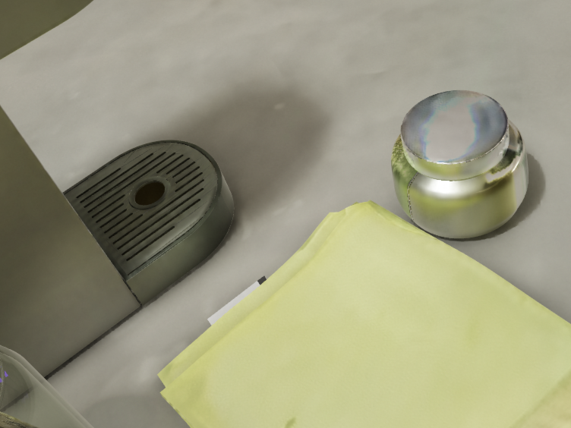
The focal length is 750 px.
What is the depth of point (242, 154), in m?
0.554
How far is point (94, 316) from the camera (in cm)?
45.8
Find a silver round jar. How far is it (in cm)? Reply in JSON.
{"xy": [489, 208], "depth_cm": 43.1}
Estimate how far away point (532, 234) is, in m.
0.445
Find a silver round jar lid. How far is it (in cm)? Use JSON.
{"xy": [439, 125], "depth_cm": 43.8}
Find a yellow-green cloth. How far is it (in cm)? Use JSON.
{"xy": [346, 404], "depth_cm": 37.1}
